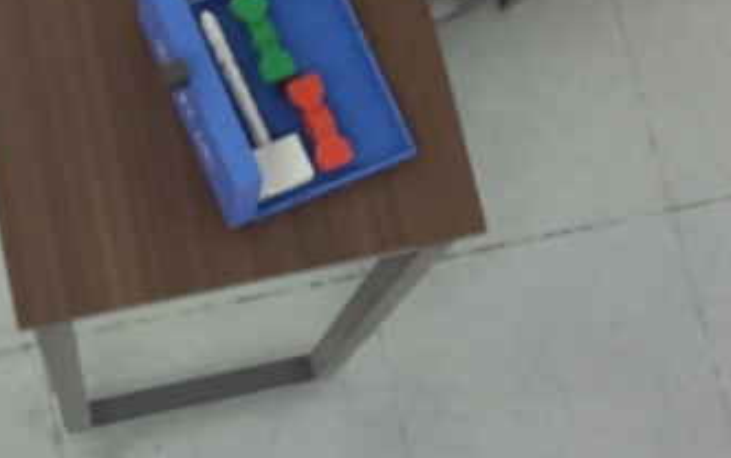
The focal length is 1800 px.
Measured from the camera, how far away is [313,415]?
2162mm

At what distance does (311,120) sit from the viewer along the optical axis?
4.174 ft

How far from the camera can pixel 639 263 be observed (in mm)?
2253

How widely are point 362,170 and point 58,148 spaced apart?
21.6 centimetres

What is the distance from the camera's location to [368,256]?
1.286 metres

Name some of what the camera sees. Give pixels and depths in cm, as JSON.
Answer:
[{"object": "red bow", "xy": [333, 144], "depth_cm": 127.6}, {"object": "stick", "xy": [278, 159], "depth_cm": 126.8}, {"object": "green bow", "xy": [265, 45], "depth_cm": 128.3}, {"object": "blue box", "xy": [348, 86], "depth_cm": 130.4}]

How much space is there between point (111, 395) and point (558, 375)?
21.28 inches

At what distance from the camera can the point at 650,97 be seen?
230.0 cm

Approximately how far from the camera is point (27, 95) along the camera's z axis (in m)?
1.276

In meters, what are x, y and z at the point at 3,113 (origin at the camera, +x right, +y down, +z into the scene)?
(-0.257, -0.082, 1.271)

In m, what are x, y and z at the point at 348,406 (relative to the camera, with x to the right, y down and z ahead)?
(-0.020, 0.212, 2.170)

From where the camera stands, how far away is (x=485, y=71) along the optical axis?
2.278 m

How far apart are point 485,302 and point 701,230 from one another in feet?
0.962

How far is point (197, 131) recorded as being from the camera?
1219mm
